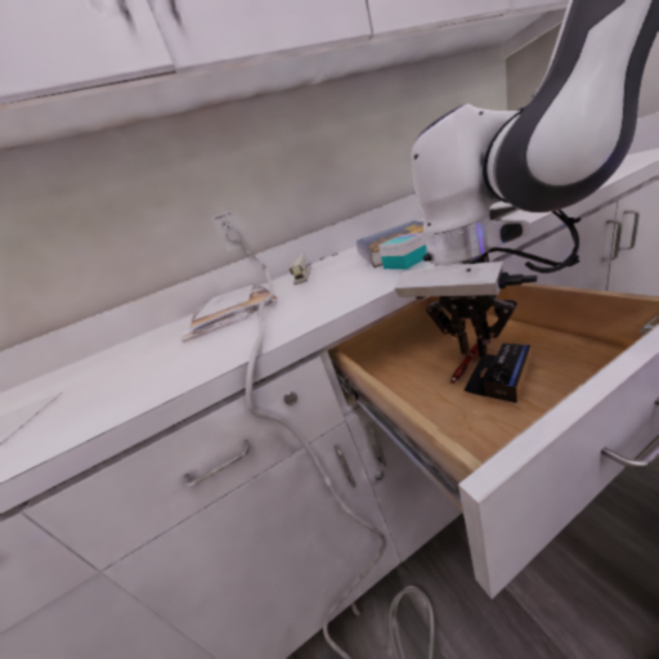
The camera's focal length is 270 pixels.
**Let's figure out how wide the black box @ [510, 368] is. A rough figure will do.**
About 8 cm, judging by the image.

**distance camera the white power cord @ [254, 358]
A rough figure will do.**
About 40 cm.

